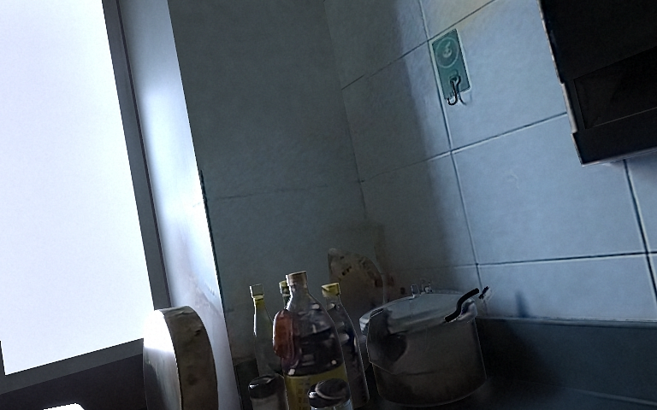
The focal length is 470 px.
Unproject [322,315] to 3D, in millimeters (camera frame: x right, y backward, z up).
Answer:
(-12, -859, -201)

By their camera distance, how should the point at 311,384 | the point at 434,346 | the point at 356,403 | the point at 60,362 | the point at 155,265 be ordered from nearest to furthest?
the point at 311,384
the point at 434,346
the point at 356,403
the point at 60,362
the point at 155,265

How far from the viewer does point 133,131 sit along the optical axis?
1.375 m

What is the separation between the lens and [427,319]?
0.879 meters

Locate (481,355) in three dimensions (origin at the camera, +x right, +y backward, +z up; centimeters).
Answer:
(30.5, -94.5, -30.2)

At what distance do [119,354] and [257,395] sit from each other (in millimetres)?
579

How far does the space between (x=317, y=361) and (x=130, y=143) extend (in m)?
0.894

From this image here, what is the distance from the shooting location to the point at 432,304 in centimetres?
93.1

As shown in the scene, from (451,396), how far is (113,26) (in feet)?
4.390

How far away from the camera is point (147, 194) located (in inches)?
53.83

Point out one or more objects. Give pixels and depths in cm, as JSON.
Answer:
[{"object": "pressure cooker", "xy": [424, 359], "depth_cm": 88.4}]

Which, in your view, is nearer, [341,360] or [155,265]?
[341,360]

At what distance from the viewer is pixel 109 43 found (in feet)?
4.531

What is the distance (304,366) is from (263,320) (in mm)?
179

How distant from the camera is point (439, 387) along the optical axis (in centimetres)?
87.9

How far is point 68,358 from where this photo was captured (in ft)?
3.919

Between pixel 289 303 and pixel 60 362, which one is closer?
pixel 289 303

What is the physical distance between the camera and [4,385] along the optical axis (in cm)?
111.4
